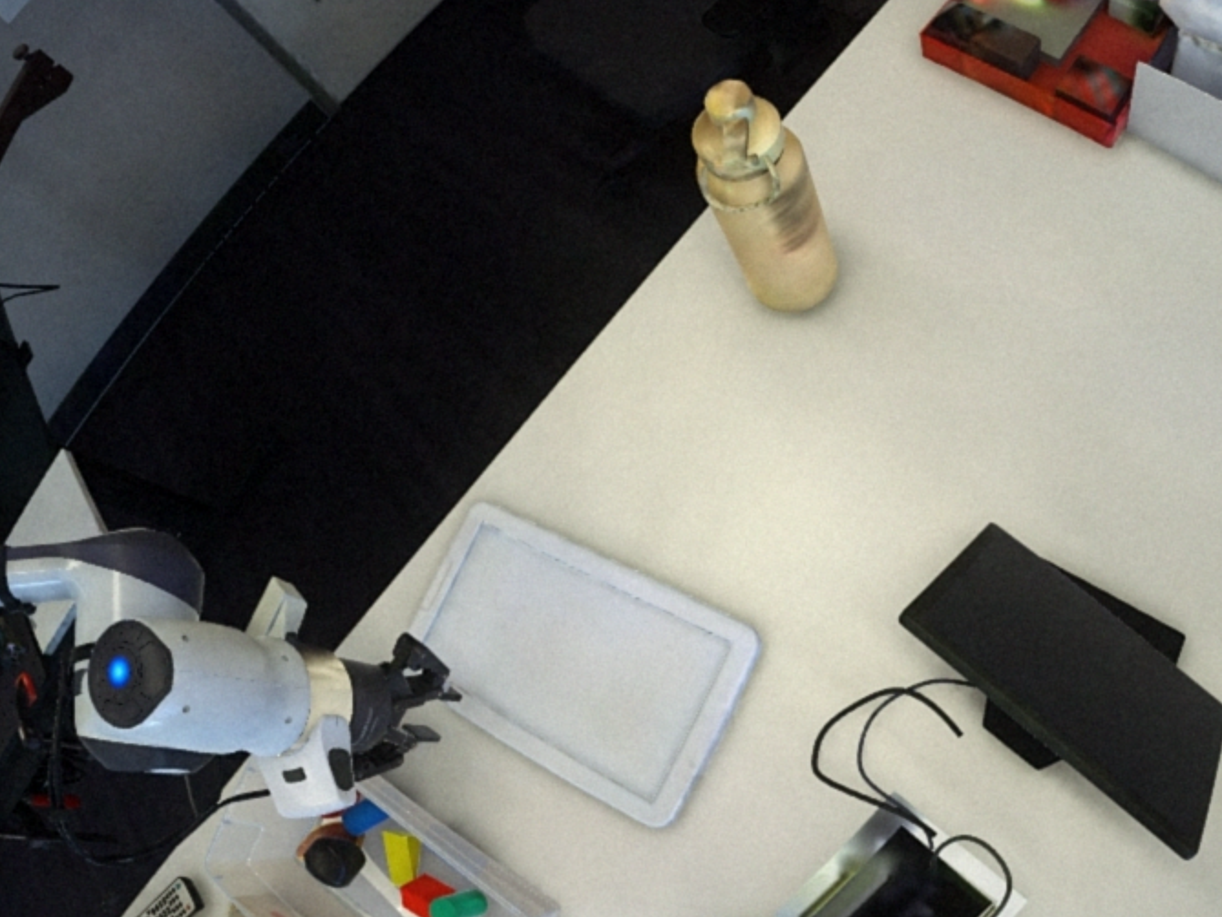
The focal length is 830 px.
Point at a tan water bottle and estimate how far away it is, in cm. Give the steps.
Position in the image: (782, 252)
Endpoints: (716, 219), (810, 172)
Apparent size = √((810 − 716)² + (219 − 172)²) = 105 px
True size ≈ 8.9 cm
Distance = focal length × true size / apparent size = 830 × 8.9 / 105 = 70.4 cm
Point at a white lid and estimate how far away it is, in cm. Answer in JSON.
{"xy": [601, 667], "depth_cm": 72.4}
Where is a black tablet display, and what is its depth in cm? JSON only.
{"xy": [1129, 685], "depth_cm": 46.1}
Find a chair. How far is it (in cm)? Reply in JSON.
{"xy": [651, 50], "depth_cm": 138.7}
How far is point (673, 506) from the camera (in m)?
0.77
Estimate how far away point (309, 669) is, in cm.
52.3
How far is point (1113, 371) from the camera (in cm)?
64.8
